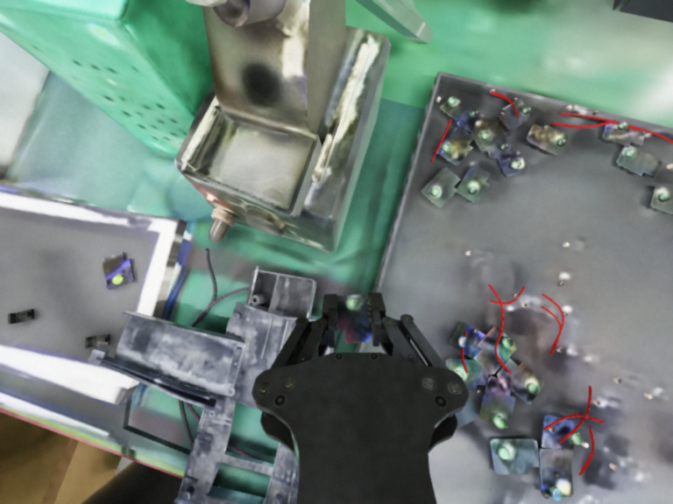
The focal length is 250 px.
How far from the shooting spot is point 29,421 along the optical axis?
0.743 ft

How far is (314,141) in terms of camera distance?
0.146 meters

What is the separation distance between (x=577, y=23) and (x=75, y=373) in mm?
608

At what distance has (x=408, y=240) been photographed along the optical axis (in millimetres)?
236

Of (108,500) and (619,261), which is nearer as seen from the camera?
(619,261)

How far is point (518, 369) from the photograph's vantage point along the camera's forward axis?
20.9 cm

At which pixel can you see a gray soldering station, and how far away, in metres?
(306, 95), 0.133 metres

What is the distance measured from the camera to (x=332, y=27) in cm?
14.2

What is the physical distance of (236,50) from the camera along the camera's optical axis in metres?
0.128

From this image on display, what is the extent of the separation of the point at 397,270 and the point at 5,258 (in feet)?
1.203

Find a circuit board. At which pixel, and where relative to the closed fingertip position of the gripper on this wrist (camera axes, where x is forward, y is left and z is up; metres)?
(111, 268), offset (0.058, 0.216, 0.018)

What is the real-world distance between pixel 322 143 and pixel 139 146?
227mm

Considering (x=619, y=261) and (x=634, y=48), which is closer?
(x=619, y=261)

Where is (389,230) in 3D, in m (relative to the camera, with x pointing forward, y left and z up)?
(0.246, -0.051, 0.021)

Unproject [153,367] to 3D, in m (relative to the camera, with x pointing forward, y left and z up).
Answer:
(0.200, 0.144, -0.091)

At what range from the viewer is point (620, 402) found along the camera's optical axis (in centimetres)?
21.0

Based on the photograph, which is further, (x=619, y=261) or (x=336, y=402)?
(x=619, y=261)

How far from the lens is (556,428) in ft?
0.666

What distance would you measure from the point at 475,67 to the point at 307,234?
0.861ft
